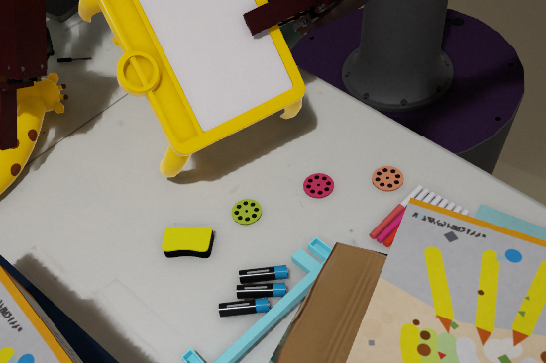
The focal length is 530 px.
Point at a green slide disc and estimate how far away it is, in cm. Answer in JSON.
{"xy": [241, 208], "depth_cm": 58.7}
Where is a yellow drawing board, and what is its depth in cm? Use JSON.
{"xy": [211, 54], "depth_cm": 52.8}
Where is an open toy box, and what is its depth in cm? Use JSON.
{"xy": [467, 344], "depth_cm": 35.0}
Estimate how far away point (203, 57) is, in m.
0.53
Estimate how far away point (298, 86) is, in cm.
54.8
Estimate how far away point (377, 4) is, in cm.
105.5
